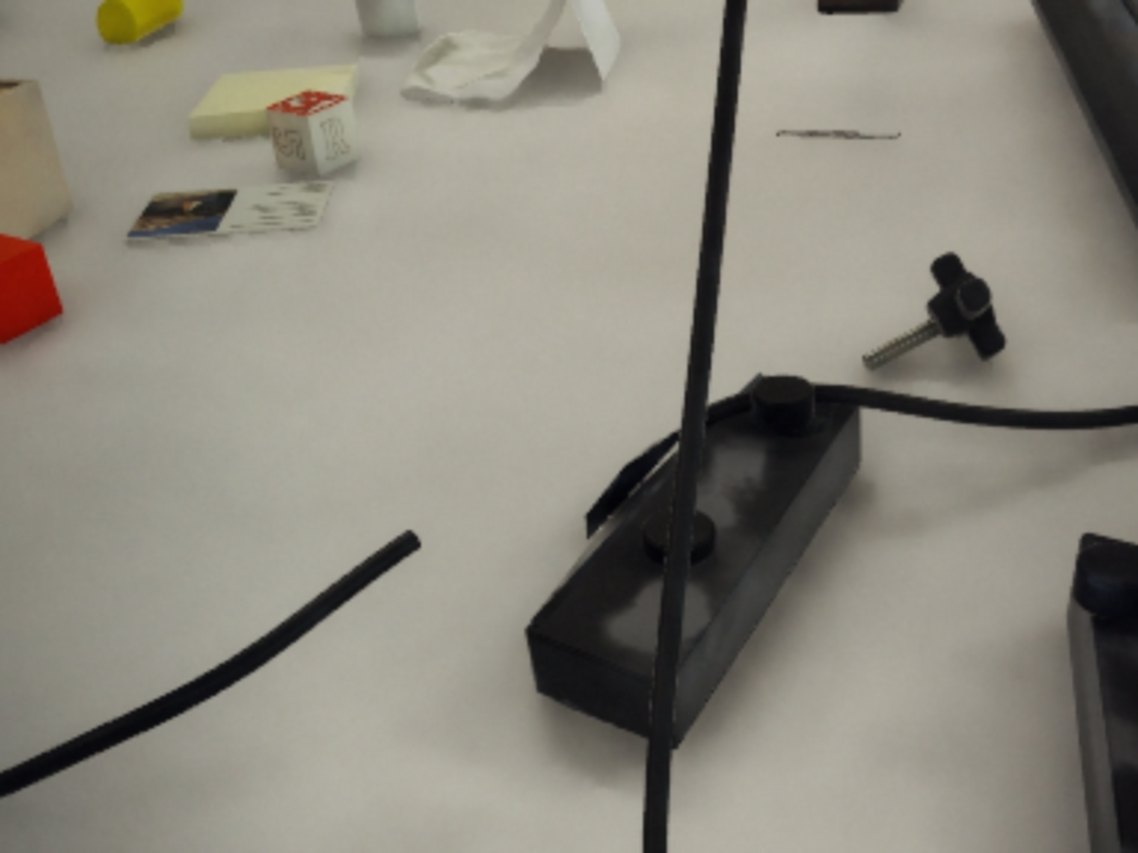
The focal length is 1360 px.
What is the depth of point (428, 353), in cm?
48.8
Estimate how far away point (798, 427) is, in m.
0.377
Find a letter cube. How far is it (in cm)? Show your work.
Location: (303, 137)
Endpoints: (272, 141), (355, 125)
Apparent size = sqrt((355 - 272)^2 + (141 - 125)^2) = 85 px
Actual size ≈ 4.0 cm
Distance = focal length * actual size / apparent size = 1360 * 4.0 / 85 = 64.0 cm
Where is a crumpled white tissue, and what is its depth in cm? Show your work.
Location: (502, 60)
Endpoints: (400, 89), (544, 44)
Apparent size = sqrt((544 - 400)^2 + (89 - 44)^2) = 151 px
Actual size ≈ 8.5 cm
Distance = focal length * actual size / apparent size = 1360 * 8.5 / 151 = 76.6 cm
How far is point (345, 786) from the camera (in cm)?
31.1
